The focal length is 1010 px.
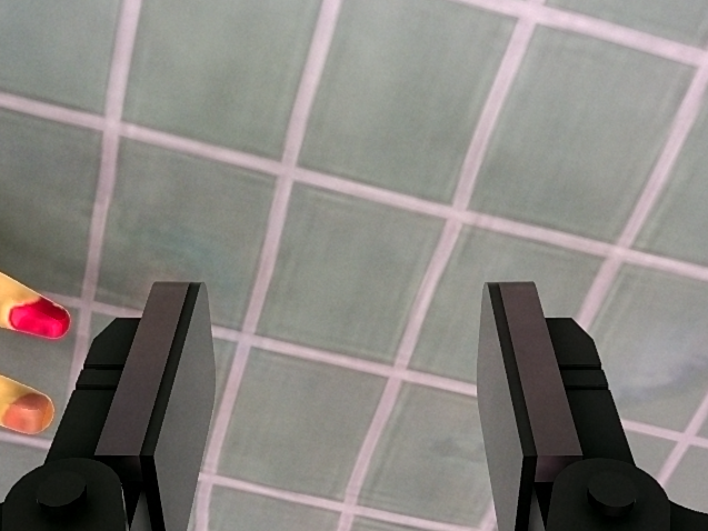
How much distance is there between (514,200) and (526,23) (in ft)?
0.130

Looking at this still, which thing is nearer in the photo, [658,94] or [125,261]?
[658,94]

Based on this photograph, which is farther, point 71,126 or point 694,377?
point 694,377

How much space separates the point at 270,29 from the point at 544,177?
0.066 m

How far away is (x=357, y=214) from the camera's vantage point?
0.222 meters

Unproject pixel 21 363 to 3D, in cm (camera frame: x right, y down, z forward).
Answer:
(-8.2, 2.4, 25.0)

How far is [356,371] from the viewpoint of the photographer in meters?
0.247

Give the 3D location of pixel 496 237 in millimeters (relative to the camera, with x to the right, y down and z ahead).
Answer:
(32, -6, 224)

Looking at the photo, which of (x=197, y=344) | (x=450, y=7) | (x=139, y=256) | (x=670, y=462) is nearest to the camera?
(x=197, y=344)

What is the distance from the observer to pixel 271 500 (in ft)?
0.888

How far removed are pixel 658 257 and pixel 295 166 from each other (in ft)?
0.276

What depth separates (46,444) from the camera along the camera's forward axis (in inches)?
10.36

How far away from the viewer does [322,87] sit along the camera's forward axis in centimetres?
20.6

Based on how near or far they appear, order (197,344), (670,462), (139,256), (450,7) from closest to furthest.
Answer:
(197,344)
(450,7)
(139,256)
(670,462)

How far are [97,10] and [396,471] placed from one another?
13.7 cm

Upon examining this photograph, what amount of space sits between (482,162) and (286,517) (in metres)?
0.117

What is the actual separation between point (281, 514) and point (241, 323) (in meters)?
0.063

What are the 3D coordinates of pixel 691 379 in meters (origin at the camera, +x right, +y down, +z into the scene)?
(0.083, 0.028, 0.246)

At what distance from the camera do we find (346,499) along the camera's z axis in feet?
0.884

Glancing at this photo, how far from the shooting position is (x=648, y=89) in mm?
205

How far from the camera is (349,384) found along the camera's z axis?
0.250 meters

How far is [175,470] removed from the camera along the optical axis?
12.3cm
